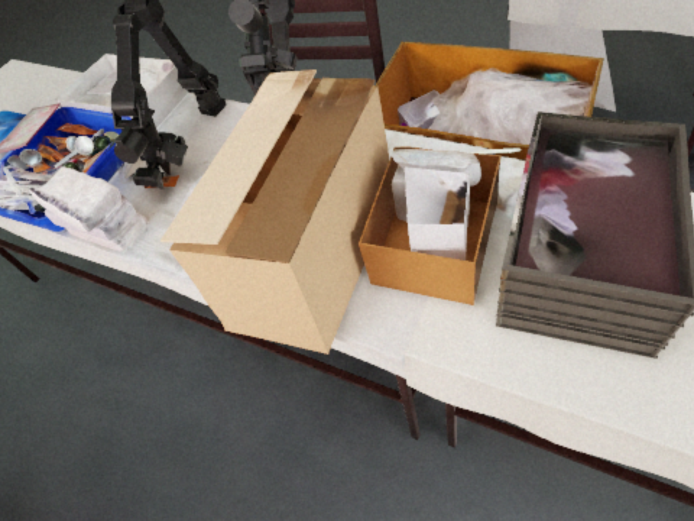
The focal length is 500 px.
| the white rectangular block located at column 435, row 190 z distance from camera (inches) | 38 |
| the spot at pixel column 2, row 194 observed depth (inches) | 56 |
| measured depth of the dark crate located at column 625, row 332 (inches) | 34 |
| the spot at pixel column 537, row 106 or the large brown cardboard box located at column 239, row 222 farther away | spot at pixel column 537, row 106 |
| the spot at pixel column 567, row 80 vs the spot at pixel column 570, row 155 nearer | spot at pixel column 570, row 155 |
| the spot at pixel column 362, row 103 distance from viewpoint (inches) | 39 |
